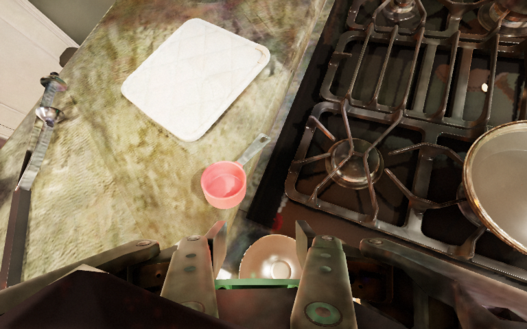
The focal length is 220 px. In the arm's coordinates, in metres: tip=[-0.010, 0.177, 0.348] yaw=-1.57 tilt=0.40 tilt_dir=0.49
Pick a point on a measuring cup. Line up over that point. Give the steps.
Measuring cup: at (229, 180)
Going straight down, the gripper lands at: (291, 244)
Offset right in the image: about -0.069 m
Offset up in the image: about 0.077 m
Image right, in the arm's axes = (cos(yaw), sin(yaw)) = (cos(-1.57), sin(-1.57)) = (0.001, -1.000)
Image up, in the arm's axes = (-sin(yaw), cos(yaw)) = (1.000, 0.001)
Move = offset right * image right + offset up * image up = -0.069 * (0.001, -1.000) + 0.077 * (1.000, 0.001) = (0.077, 0.069) m
Target = tip + move = (-0.010, 0.177) + (0.077, 0.069) = (0.067, 0.246) m
Length of the move = sqrt(0.077^2 + 0.069^2) = 0.103 m
Lined up to begin with (within 0.02 m)? 0.103 >= 0.02, so no
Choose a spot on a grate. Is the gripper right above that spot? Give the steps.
Grate: at (415, 220)
Going straight down, the gripper lands at: (291, 244)
Offset right in the image: about 0.205 m
Offset up in the image: about 0.038 m
Image right, in the arm's axes = (cos(yaw), sin(yaw)) = (cos(-1.57), sin(-1.57)) = (0.001, -1.000)
Image up, in the arm's axes = (-sin(yaw), cos(yaw)) = (1.000, 0.001)
Move = offset right * image right + offset up * image up = 0.205 * (0.001, -1.000) + 0.038 * (1.000, 0.001) = (0.038, -0.205) m
Target = tip + move = (-0.010, 0.177) + (0.038, -0.205) = (0.028, -0.028) m
Length of the move = sqrt(0.038^2 + (-0.205)^2) = 0.208 m
Lined up (within 0.02 m)? 0.208 >= 0.02, so no
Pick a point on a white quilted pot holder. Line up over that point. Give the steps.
White quilted pot holder: at (199, 96)
Going straight down, the gripper lands at: (291, 244)
Offset right in the image: about -0.126 m
Offset up in the image: about 0.219 m
Image right, in the arm's axes = (cos(yaw), sin(yaw)) = (cos(-1.57), sin(-1.57)) = (0.001, -1.000)
Image up, in the arm's axes = (-sin(yaw), cos(yaw)) = (1.000, 0.001)
Move = offset right * image right + offset up * image up = -0.126 * (0.001, -1.000) + 0.219 * (1.000, 0.001) = (0.219, 0.126) m
Target = tip + move = (-0.010, 0.177) + (0.219, 0.126) = (0.209, 0.303) m
Length of the move = sqrt(0.219^2 + 0.126^2) = 0.253 m
Lined up to begin with (within 0.02 m)? 0.253 >= 0.02, so no
